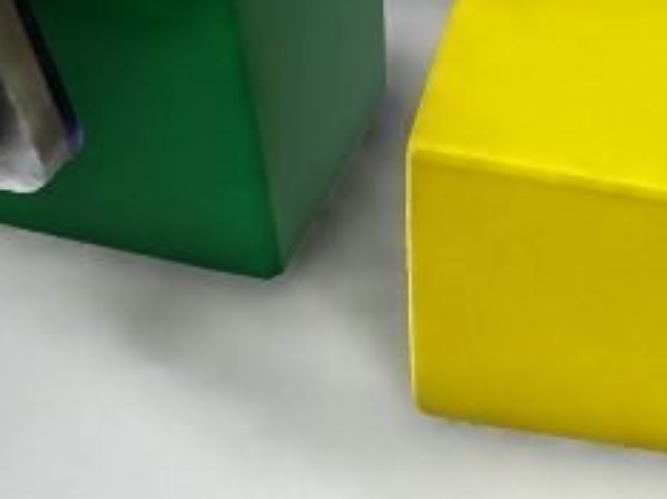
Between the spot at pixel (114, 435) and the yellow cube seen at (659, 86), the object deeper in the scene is the spot at pixel (114, 435).
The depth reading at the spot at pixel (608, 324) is ninety-one millimetres.
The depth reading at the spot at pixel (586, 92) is eighty-four millimetres.
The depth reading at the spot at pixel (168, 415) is one hundred twenty-three millimetres.
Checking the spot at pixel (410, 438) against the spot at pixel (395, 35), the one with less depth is the spot at pixel (410, 438).
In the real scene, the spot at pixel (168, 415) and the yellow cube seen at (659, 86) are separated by seventy-six millimetres, point to point.
